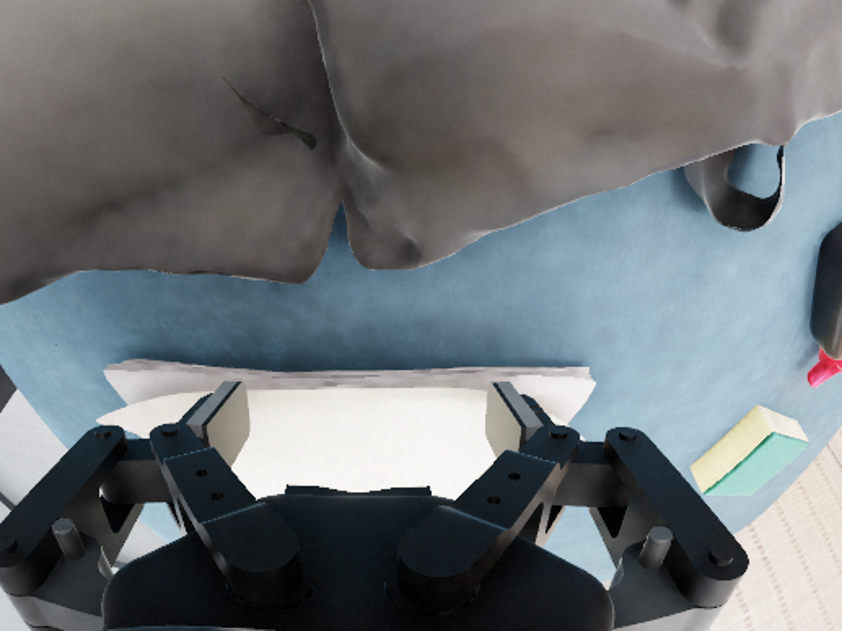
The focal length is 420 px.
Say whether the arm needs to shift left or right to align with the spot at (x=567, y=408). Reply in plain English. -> right
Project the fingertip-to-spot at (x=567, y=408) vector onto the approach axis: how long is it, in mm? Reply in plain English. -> The spot at (x=567, y=408) is 16mm ahead.
